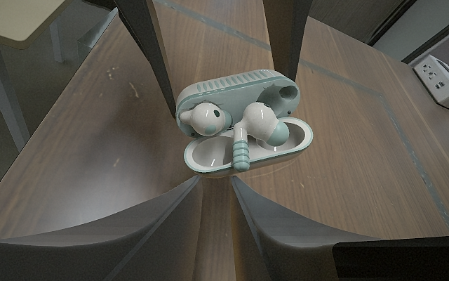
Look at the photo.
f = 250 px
The lateral offset of pixel (403, 218) from the gripper fingertips is 21 cm to the right.
The lateral offset of the earbud at (261, 128) from the gripper fingertips is 2 cm to the right.
The lateral offset of pixel (393, 120) from the gripper fingertips is 30 cm to the right.
The lateral offset of pixel (419, 203) from the gripper fingertips is 25 cm to the right.
Along where the gripper points, the separation between its tips and the earbud at (261, 128) is 1 cm.
